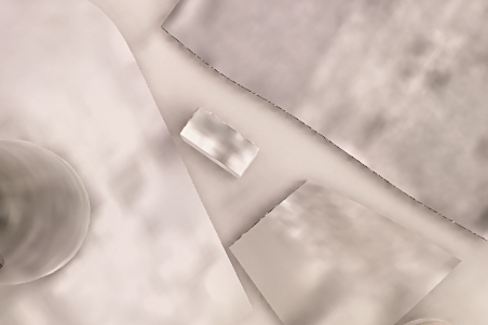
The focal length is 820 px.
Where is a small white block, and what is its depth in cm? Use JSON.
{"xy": [232, 153], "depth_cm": 49.9}
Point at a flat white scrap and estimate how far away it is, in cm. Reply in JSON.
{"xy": [296, 265], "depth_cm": 50.7}
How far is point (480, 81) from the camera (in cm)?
53.6
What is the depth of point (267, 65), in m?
0.517
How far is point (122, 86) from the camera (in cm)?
51.7
